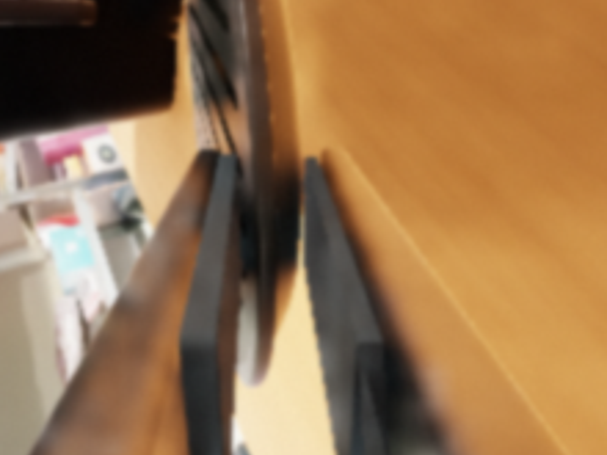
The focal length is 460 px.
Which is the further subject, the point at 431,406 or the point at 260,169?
the point at 260,169

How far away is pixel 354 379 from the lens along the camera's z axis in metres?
0.040

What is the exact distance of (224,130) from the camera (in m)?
0.082

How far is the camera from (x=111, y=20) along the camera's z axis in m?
0.243

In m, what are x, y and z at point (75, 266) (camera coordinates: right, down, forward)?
(-0.783, 0.105, 1.503)

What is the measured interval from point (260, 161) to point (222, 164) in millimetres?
16

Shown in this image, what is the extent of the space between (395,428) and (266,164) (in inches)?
1.19

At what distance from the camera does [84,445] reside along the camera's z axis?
0.027 meters

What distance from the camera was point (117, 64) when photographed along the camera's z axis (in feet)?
0.876

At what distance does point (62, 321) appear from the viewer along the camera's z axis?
55.71 inches

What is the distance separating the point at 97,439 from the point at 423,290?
0.027 metres

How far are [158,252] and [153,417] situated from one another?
0.060ft

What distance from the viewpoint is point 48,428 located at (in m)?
0.028

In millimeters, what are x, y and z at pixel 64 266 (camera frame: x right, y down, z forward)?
(-816, 105, 1491)

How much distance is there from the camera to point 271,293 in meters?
0.064
